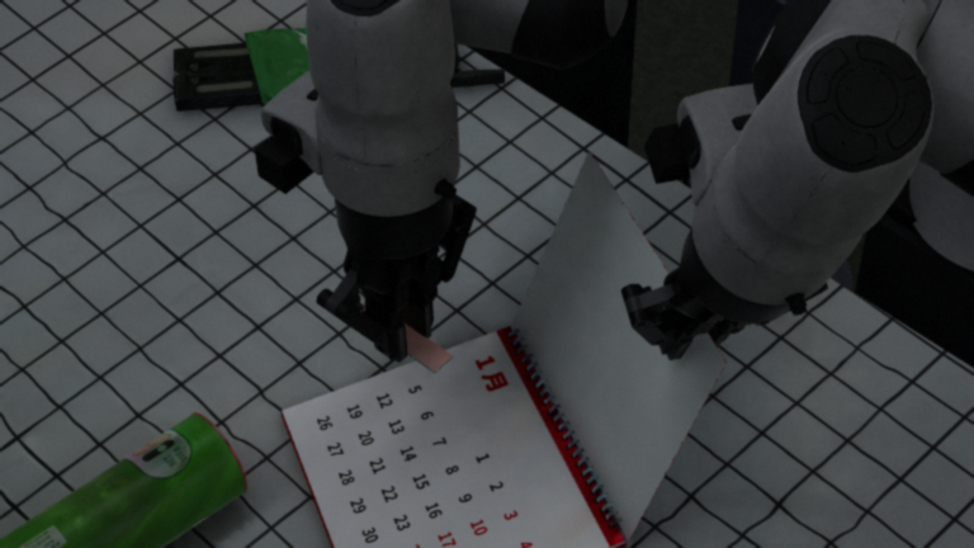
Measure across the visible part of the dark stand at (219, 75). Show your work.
True size ≈ 6.6 cm
Edge pixels: (172, 80), (254, 73)
Size in the image = √((254 - 172)² + (80 - 73)²) = 82 px
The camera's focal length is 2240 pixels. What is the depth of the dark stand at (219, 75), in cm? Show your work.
Distance = focal length × true size / size in the image = 2240 × 6.6 / 82 = 180.3 cm
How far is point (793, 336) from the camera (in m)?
1.649
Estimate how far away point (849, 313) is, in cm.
166.2
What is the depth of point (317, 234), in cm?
171.5
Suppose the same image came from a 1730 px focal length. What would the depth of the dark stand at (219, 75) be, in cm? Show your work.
Distance = focal length × true size / size in the image = 1730 × 6.6 / 82 = 139.2 cm
